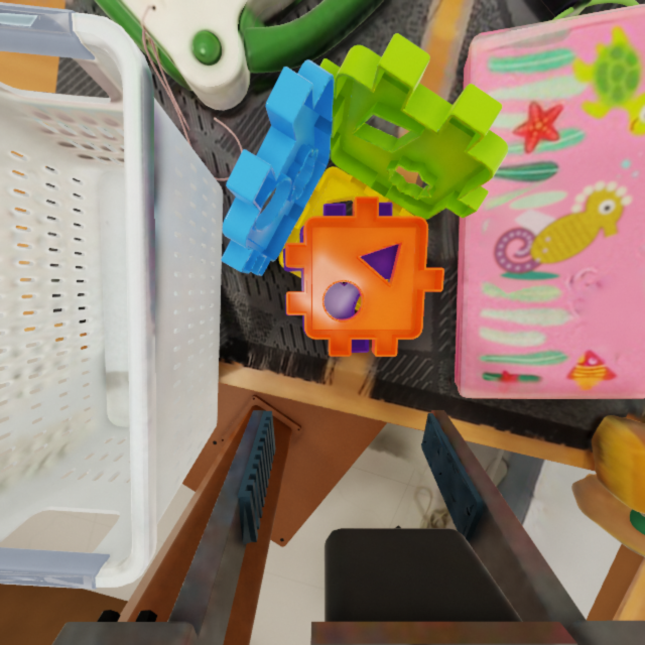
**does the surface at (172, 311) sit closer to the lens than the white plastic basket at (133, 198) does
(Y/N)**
N

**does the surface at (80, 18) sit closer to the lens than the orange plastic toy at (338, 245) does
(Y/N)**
Y

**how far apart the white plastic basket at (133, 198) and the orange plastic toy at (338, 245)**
13.3 centimeters

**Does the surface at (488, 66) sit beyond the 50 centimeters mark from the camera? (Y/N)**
N

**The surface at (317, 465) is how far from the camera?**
77.7 centimeters

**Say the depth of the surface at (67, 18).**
10.4 centimeters

